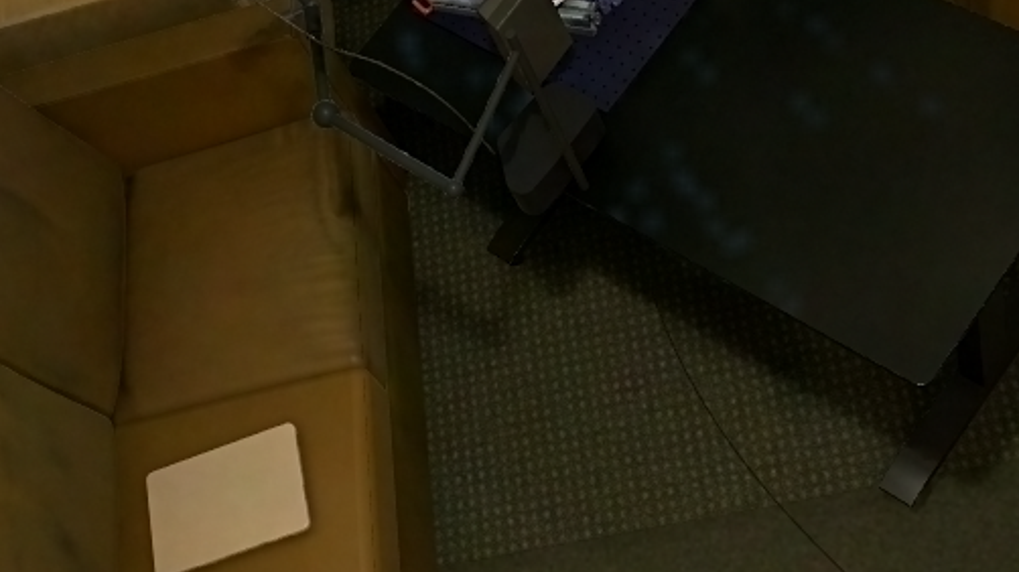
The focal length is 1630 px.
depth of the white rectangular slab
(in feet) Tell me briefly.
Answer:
Looking through the camera, the white rectangular slab is about 9.5 ft away.
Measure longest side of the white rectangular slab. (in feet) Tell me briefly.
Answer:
The maximum extent of the white rectangular slab is roughly 1.0 ft.
